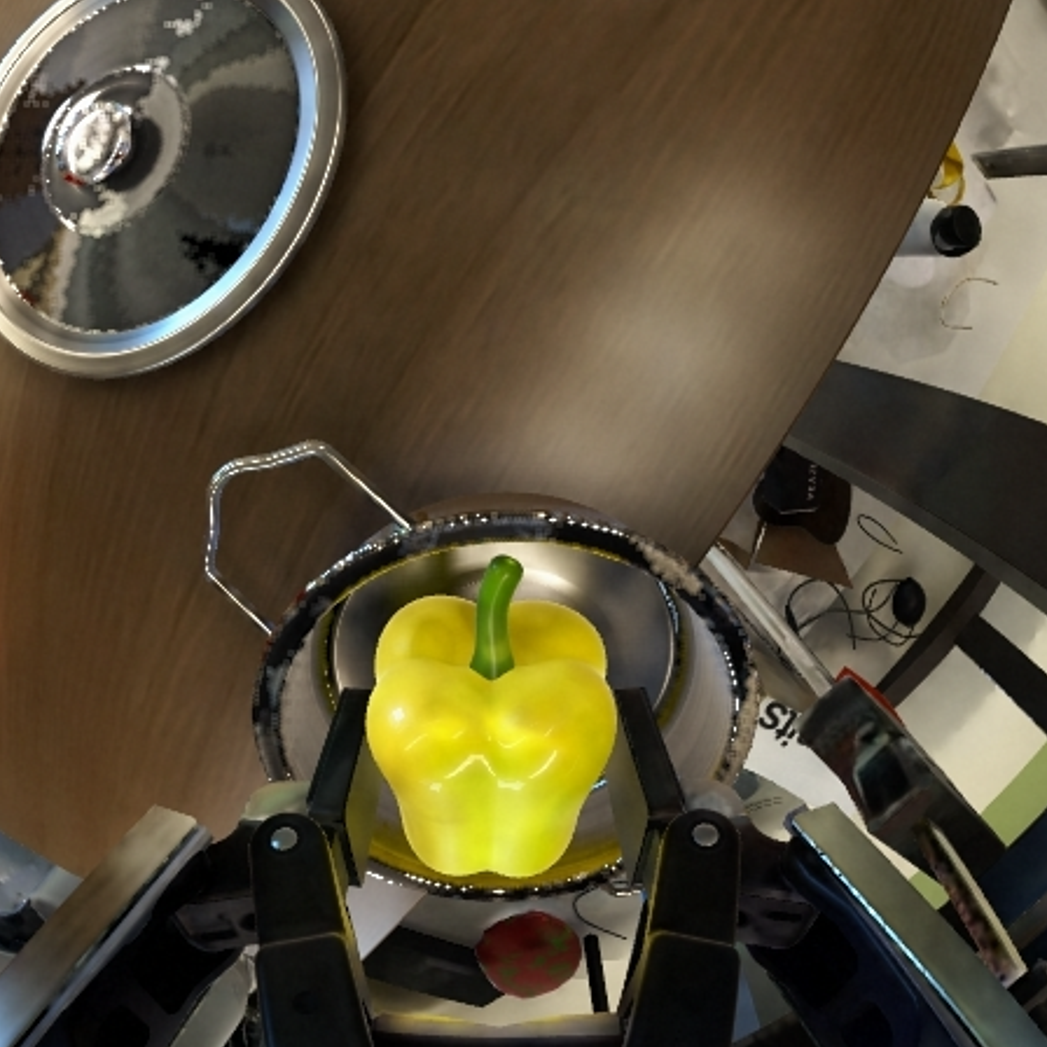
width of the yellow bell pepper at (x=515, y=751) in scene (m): 0.041
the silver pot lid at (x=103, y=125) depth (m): 0.071
